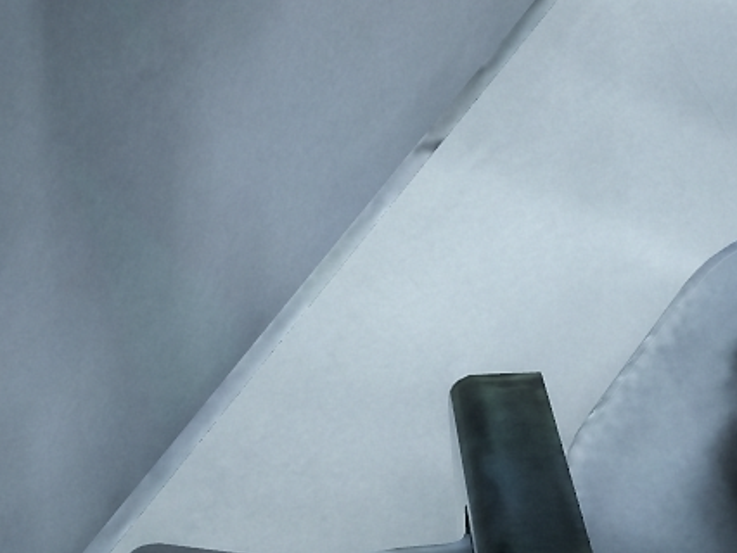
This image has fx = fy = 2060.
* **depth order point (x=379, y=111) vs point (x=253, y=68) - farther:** point (x=379, y=111)
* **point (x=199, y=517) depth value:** 9.2 in
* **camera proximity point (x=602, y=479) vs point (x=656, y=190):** point (x=602, y=479)
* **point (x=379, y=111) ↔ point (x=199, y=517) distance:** 2.1 in
